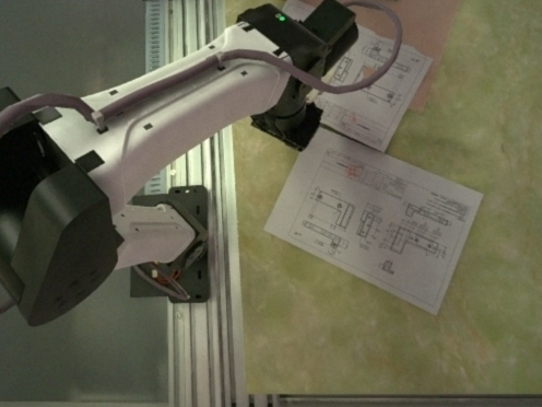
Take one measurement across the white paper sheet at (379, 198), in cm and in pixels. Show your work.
Actual size ≈ 20.9 cm
Edges: (350, 272), (396, 158)
Apparent size = sqrt((396 - 350)^2 + (272 - 158)^2) = 123 px
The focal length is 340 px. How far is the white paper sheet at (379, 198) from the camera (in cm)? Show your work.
Distance = focal length * actual size / apparent size = 340 * 20.9 / 123 = 57.8 cm
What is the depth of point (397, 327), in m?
0.53
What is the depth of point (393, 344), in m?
0.52
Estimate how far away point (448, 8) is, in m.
0.62
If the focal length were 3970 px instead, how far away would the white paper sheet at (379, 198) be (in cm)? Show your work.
Distance = focal length * actual size / apparent size = 3970 * 20.9 / 123 = 674.6 cm
